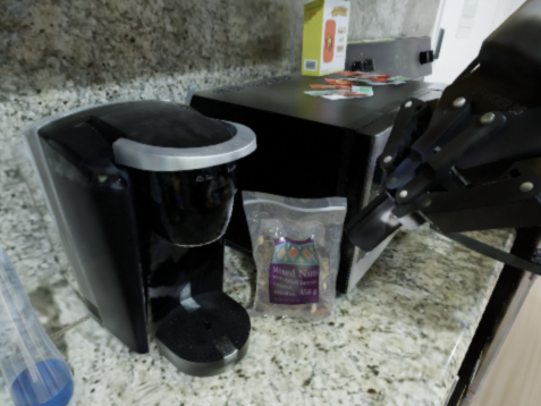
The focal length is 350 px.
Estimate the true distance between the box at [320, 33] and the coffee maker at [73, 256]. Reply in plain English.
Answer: It comes to 642 mm.
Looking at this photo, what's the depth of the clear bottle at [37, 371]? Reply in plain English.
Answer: Roughly 380 mm from the viewpoint.
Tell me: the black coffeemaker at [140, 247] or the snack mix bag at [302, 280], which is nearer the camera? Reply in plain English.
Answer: It looks like the black coffeemaker is nearer.
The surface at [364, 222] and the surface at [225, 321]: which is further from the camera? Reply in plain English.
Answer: That's the surface at [225, 321].
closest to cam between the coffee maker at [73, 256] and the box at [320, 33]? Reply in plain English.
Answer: The coffee maker, by the look of it.
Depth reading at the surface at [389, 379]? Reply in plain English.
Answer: Somewhere near 465 mm.
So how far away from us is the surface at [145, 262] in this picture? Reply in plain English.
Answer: Maybe 439 mm.
